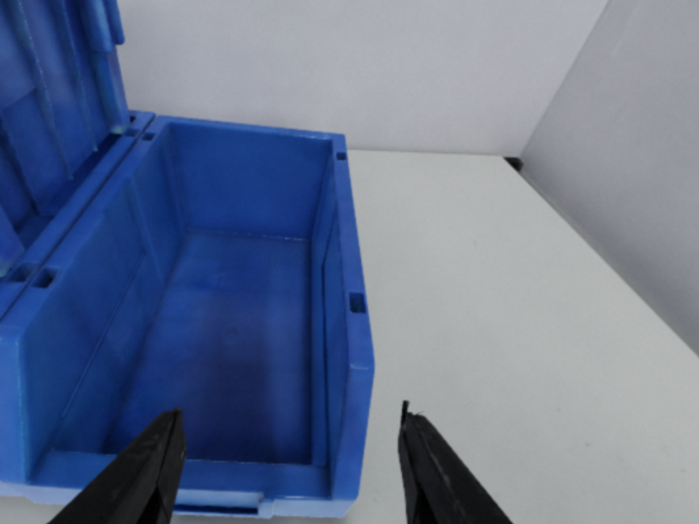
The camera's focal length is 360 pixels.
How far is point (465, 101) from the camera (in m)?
0.496
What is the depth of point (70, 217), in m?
0.191
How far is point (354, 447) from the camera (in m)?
0.153
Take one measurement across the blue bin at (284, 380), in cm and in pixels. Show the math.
Real size: about 15.1 cm
Opposite edges: (14, 302), (370, 330)
Size in the image = sqrt((370 - 14)^2 + (330 - 302)^2) = 357 px
